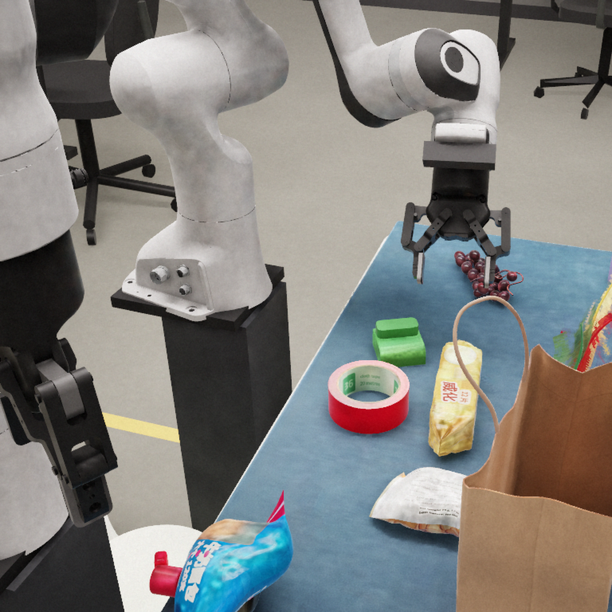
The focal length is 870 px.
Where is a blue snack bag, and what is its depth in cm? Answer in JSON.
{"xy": [243, 553], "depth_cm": 77.2}
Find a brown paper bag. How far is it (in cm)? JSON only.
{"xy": [572, 463], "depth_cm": 81.1}
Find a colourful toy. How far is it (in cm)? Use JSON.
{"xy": [589, 352], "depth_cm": 100.4}
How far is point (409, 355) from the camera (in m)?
1.172
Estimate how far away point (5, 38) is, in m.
0.364
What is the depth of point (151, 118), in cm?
106.9
